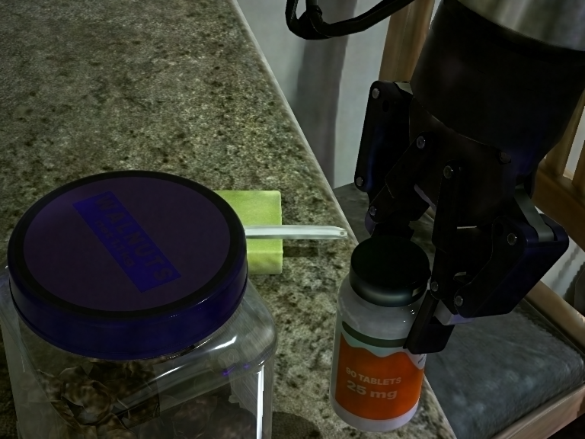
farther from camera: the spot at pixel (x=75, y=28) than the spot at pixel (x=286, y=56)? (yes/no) no
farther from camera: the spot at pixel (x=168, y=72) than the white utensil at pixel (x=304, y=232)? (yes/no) yes
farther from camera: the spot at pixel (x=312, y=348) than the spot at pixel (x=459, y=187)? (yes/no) yes
